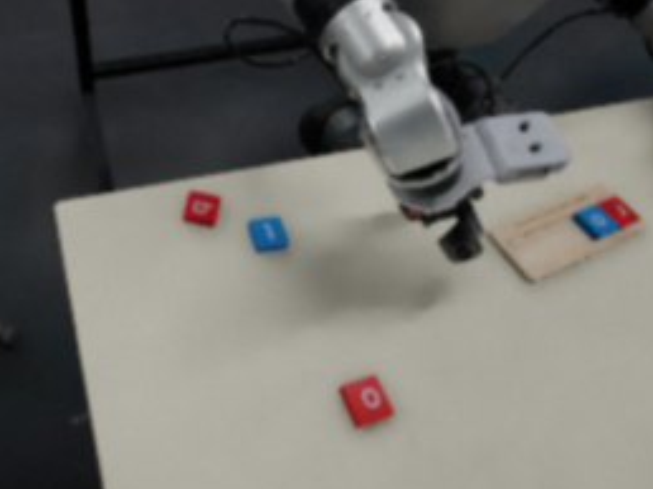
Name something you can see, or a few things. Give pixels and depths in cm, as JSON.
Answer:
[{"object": "wooden tray", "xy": [530, 244], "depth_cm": 57.9}]

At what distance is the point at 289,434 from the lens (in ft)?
1.31

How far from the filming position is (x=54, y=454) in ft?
3.15

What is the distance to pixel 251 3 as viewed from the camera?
1957 millimetres

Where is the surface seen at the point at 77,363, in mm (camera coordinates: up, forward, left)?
(-273, 1058, 595)

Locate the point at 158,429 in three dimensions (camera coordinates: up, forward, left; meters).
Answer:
(-0.137, 0.365, 0.135)

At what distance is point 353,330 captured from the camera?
1.519 feet

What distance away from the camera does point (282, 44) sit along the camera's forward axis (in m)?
1.68

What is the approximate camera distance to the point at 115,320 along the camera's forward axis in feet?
1.28

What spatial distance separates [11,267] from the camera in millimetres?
1102

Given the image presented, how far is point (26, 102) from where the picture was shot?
4.464 ft
